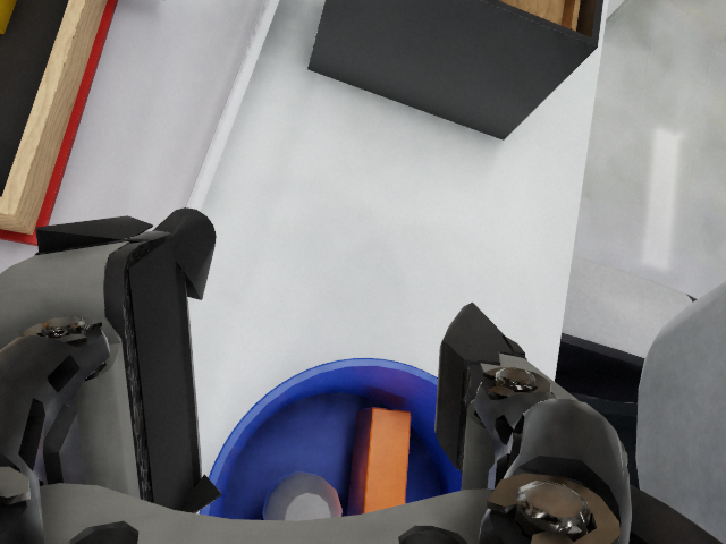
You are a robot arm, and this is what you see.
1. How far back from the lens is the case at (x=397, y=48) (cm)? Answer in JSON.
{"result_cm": 29.8}
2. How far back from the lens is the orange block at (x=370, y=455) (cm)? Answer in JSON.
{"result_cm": 24.9}
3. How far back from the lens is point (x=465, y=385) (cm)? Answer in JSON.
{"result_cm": 9.8}
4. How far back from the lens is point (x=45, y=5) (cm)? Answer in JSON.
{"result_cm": 29.4}
